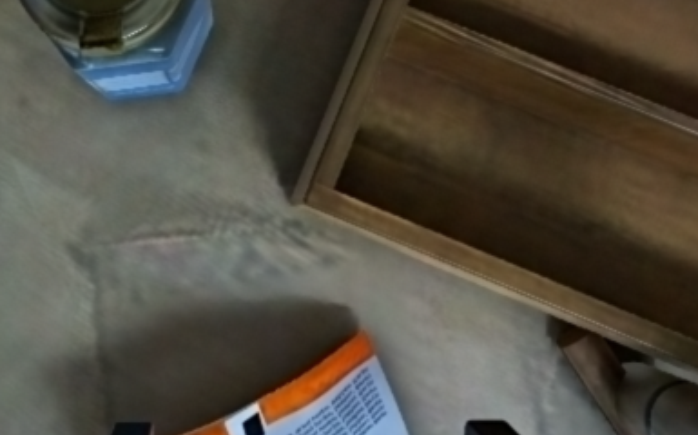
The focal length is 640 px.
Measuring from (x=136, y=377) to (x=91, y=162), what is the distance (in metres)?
0.086

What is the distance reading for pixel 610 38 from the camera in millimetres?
263

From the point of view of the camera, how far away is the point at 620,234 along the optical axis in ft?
0.868

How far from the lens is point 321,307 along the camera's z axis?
254 mm

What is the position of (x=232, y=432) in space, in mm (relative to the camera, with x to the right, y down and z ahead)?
(-39, 71, 213)

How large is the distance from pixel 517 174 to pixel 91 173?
16.2 cm

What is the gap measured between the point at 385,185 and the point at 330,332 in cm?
6.0

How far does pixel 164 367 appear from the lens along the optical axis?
0.244 meters

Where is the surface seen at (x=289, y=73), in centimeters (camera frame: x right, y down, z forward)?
(-2.4, -5.7, 25.1)

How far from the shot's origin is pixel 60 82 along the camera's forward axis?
235 millimetres

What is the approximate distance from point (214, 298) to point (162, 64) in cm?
9.6

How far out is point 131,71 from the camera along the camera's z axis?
0.196 metres

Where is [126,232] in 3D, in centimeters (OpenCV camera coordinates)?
(-8.7, 0.6, 24.0)

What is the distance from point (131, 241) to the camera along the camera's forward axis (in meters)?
0.241

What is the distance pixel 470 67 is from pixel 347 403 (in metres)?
0.125

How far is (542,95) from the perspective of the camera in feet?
0.768

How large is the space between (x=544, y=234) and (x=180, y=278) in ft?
0.452

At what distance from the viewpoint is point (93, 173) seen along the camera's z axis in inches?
9.36
